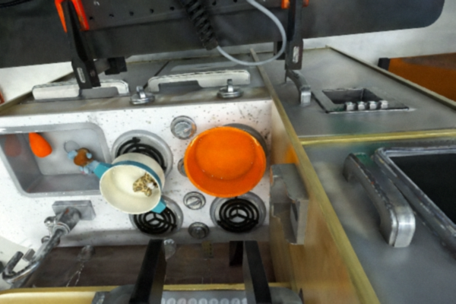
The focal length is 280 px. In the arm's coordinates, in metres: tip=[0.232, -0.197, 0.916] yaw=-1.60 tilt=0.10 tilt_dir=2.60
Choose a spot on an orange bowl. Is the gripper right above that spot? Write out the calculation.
Orange bowl: at (225, 160)
Going straight down, the gripper lands at: (224, 31)
Offset right in the image ≈ 0.012 m
Offset up in the image ≈ -0.189 m
Image right, in the arm's axes = (cos(yaw), sin(yaw)) = (cos(-1.60), sin(-1.60)) = (-0.029, -1.000)
Image up, in the arm's axes = (-sin(yaw), cos(yaw)) = (1.000, -0.029)
Move = offset right × image right + offset up × image up = 0.012 × (-0.029, -1.000) + (-0.189) × (1.000, -0.029) = (-0.189, -0.007) m
Target = tip + move = (0.232, -0.197) + (-0.189, -0.007) = (0.043, -0.204) m
Length of the move = √((-0.189)² + (-0.007)²) = 0.189 m
Lined up (within 0.02 m)? 0.189 ≥ 0.02, so no
